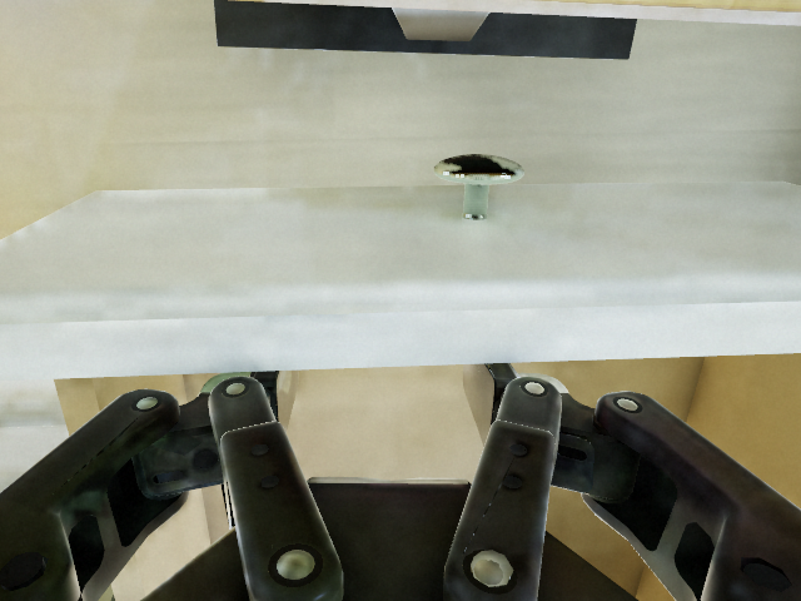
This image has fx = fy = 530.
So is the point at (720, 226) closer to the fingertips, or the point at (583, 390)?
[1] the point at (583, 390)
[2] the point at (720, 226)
2
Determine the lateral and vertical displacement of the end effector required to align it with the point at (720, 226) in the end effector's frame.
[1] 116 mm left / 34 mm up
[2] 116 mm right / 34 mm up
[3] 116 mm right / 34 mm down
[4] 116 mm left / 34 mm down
2
